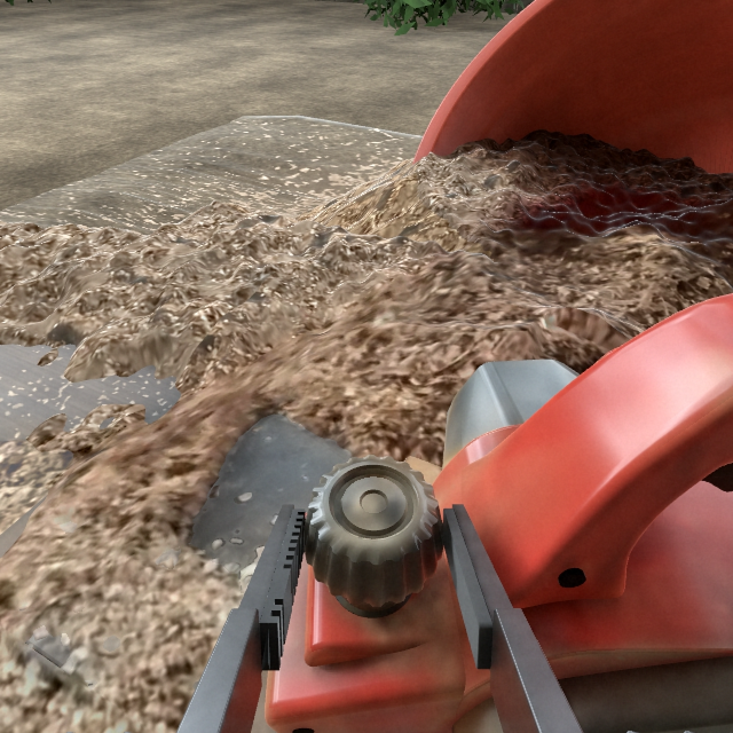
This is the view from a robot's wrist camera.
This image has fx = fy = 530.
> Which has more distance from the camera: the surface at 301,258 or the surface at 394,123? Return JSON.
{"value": "surface at 394,123"}
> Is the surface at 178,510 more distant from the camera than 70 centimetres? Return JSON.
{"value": false}
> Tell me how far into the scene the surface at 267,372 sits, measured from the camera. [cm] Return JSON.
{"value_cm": 37.7}
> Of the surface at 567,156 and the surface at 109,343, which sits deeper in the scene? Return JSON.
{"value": "surface at 567,156"}
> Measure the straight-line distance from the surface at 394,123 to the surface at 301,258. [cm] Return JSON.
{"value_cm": 145.2}
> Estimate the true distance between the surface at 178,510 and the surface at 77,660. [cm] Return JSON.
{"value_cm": 7.8}
